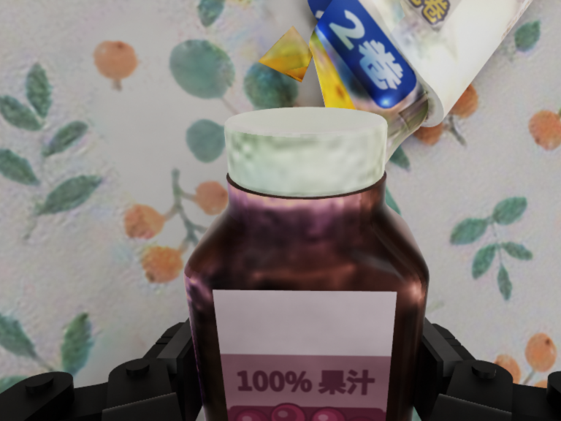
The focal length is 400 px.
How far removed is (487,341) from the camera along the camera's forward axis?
225 millimetres

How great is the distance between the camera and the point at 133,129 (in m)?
0.215

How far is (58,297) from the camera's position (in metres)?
0.208

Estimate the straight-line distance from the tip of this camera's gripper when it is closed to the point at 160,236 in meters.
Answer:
0.112

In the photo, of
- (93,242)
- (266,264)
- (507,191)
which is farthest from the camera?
(507,191)

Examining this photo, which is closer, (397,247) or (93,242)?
(397,247)

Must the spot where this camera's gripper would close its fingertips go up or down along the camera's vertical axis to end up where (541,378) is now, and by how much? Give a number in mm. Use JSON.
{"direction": "down", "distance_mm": 59}

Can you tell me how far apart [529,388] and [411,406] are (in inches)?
1.27

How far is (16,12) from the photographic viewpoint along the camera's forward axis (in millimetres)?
214

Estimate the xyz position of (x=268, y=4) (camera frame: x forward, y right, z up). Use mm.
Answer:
(225, -6, 117)

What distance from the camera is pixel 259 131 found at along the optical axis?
0.083 meters

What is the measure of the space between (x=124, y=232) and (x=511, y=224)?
8.73 inches

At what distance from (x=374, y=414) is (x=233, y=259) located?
0.058m

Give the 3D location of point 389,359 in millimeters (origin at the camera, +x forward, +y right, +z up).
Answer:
(98, 28, -38)

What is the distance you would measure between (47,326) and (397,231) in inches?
7.40

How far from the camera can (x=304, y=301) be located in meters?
0.094

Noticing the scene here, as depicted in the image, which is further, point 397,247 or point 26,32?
point 26,32

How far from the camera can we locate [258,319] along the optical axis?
9.7 cm

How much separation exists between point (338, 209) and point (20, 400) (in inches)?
2.93

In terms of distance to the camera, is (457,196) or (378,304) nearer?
(378,304)

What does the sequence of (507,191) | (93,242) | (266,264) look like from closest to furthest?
(266,264), (93,242), (507,191)

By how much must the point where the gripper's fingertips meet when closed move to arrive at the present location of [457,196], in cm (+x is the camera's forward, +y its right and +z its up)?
(9.5, 9.6, 5.1)

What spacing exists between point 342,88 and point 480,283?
142 millimetres

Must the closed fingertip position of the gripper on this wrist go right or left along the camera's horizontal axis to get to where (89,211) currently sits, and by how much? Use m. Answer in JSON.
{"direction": "left", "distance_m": 0.106}

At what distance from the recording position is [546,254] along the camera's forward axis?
0.759 ft

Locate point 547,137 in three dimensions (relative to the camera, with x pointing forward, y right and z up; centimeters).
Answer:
(23.6, 16.9, 4.6)

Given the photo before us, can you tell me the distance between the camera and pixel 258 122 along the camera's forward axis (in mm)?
92
